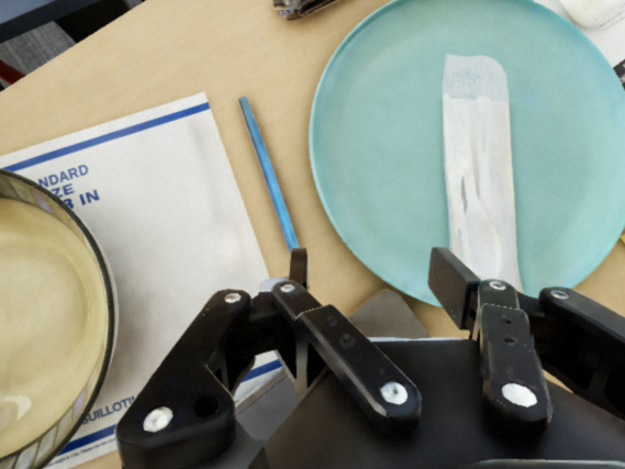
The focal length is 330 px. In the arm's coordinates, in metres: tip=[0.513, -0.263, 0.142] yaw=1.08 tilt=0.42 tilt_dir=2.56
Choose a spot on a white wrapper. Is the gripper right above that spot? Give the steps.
White wrapper: at (478, 208)
Spot straight below the gripper: (338, 257)
Offset right in the image ≈ 0.107 m
Offset up in the image ≈ 0.037 m
Image right, in the arm's axes = (cos(yaw), sin(yaw)) = (cos(1.08), sin(1.08)) = (0.471, 0.882)
Image up, in the arm's axes = (-sin(yaw), cos(yaw)) = (-0.882, 0.471)
Move = offset right × image right + offset up × image up = 0.107 × (0.471, 0.882) + 0.037 × (-0.882, 0.471) = (0.018, 0.112) m
Goal = tip + move = (0.513, -0.263) + (0.018, 0.112) = (0.531, -0.151) m
Distance to move = √(0.018² + 0.112²) = 0.113 m
Lined up (within 0.02 m)? 0.113 ≥ 0.02, so no
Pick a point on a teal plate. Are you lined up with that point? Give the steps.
Teal plate: at (554, 144)
Spot straight below the gripper: (338, 257)
Offset right in the image ≈ 0.185 m
Offset up in the image ≈ 0.093 m
Image right, in the arm's axes = (cos(yaw), sin(yaw)) = (cos(1.08), sin(1.08)) = (0.471, 0.882)
Image up, in the arm's axes = (-sin(yaw), cos(yaw)) = (-0.882, 0.471)
Move = offset right × image right + offset up × image up = 0.185 × (0.471, 0.882) + 0.093 × (-0.882, 0.471) = (0.005, 0.207) m
Goal = tip + move = (0.513, -0.263) + (0.005, 0.207) = (0.518, -0.056) m
Distance to move = √(0.005² + 0.207²) = 0.207 m
Lined up (within 0.02 m)? 0.207 ≥ 0.02, so no
